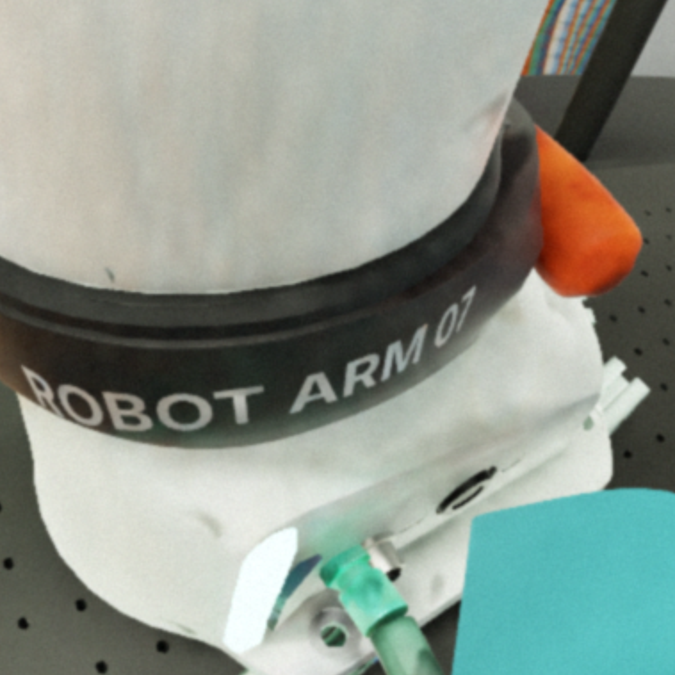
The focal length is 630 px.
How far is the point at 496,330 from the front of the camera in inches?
5.70

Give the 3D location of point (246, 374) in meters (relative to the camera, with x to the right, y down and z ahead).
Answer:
(-0.013, 0.005, 0.091)

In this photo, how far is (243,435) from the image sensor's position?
0.344 ft

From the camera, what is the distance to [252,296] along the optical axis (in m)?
0.084

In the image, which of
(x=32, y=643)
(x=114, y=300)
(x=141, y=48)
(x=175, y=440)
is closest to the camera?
(x=141, y=48)

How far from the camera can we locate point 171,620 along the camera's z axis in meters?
0.173

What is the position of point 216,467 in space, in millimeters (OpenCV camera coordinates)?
(-23, 24, 115)

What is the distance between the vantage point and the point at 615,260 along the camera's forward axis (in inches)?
4.44

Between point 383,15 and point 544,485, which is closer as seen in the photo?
point 383,15

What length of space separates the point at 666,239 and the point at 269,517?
0.382m

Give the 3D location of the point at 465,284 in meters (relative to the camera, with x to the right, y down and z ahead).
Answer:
(0.021, -0.009, 0.103)

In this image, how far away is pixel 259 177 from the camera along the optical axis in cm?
7.0

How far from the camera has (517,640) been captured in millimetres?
94

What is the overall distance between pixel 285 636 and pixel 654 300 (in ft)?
0.982

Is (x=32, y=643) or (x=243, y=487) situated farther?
(x=32, y=643)

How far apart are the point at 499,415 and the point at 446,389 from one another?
0.025 metres

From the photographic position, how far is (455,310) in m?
0.101

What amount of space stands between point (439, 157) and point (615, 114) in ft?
1.830

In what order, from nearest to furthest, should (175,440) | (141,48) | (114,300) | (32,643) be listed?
(141,48) → (114,300) → (175,440) → (32,643)

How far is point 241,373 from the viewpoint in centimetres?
9.0

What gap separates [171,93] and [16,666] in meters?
0.224
